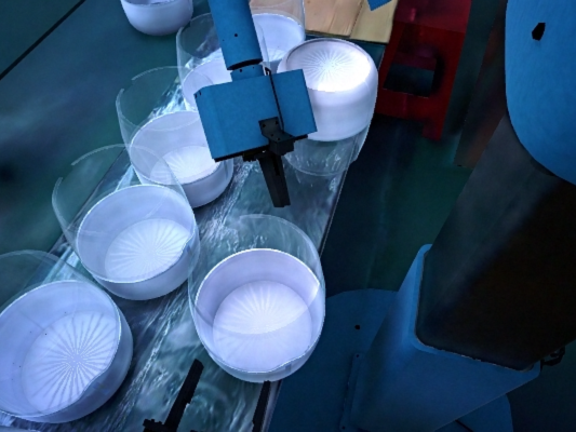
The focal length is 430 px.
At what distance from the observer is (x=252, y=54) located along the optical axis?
1.698ft

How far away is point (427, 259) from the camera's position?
0.527 m

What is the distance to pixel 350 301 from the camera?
110.3 cm

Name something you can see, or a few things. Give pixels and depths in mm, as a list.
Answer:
- rounded container (126,188): 616 mm

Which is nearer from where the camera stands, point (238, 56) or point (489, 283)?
point (489, 283)

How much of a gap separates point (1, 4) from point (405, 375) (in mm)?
1252

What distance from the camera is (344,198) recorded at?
1643 mm

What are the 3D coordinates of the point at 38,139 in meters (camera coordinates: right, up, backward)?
(-0.476, 0.145, -0.807)

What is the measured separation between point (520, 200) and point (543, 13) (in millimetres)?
118

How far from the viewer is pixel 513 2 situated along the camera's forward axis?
25.8 centimetres

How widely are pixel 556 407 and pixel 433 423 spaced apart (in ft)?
2.457

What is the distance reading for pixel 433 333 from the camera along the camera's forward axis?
0.453 meters

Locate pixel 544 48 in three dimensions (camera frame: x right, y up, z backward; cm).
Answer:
(11.2, 7.3, -18.7)

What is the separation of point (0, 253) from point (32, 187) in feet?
0.434

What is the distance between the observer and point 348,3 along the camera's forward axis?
41.03 inches

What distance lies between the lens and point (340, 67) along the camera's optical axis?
640 millimetres

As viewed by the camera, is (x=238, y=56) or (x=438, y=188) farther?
(x=438, y=188)

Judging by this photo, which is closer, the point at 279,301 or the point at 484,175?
the point at 484,175
